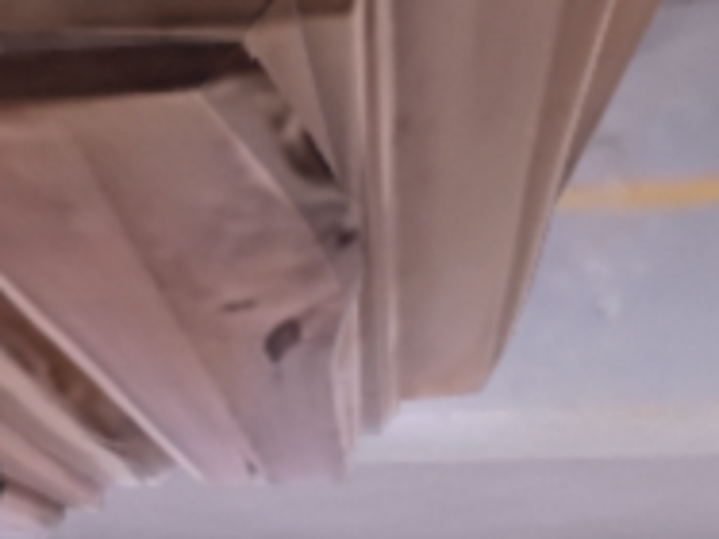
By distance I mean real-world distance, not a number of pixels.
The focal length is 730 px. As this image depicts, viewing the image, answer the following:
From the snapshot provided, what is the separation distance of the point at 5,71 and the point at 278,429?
34.6cm

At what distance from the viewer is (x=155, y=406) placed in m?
0.477

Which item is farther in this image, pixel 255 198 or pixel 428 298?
pixel 428 298

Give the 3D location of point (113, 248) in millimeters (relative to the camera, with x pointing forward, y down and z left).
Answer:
(298, -8, 103)

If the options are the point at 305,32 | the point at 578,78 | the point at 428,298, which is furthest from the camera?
the point at 428,298

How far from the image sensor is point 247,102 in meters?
0.236

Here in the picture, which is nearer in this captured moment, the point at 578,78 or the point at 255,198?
the point at 255,198

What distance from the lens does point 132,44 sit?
9.05 inches

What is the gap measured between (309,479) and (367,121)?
0.434 meters

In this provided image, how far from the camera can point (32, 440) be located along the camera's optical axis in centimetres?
55.0

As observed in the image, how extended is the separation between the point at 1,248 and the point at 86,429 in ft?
0.835

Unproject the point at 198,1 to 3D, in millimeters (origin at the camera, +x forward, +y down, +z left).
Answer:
(232, -83, 52)

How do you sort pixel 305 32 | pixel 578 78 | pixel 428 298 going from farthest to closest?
1. pixel 428 298
2. pixel 578 78
3. pixel 305 32

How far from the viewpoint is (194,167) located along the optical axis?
25.1 centimetres

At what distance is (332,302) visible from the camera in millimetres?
341

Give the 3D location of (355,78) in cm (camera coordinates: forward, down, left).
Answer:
(27.9, -7.1, 0.3)

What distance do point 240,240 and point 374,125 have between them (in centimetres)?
7.7

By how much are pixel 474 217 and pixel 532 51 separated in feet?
0.424

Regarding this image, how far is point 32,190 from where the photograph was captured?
0.863 feet

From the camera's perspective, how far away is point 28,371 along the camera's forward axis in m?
0.431

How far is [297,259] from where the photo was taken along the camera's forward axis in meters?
0.306

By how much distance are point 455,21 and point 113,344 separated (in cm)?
23.7
